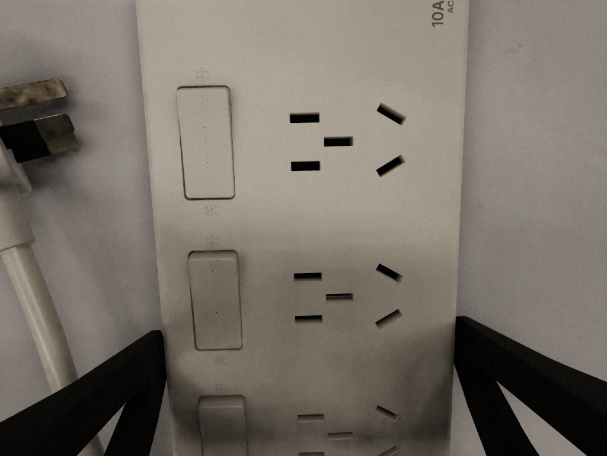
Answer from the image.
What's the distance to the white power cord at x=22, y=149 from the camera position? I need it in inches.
About 4.6 in
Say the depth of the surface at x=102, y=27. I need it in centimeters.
About 12.0 cm
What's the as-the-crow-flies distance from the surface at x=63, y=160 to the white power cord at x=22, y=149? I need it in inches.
About 0.5 in
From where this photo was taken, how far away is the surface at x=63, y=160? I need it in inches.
About 5.0 in
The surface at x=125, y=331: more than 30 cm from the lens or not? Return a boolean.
False
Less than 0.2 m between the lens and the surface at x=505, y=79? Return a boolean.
True
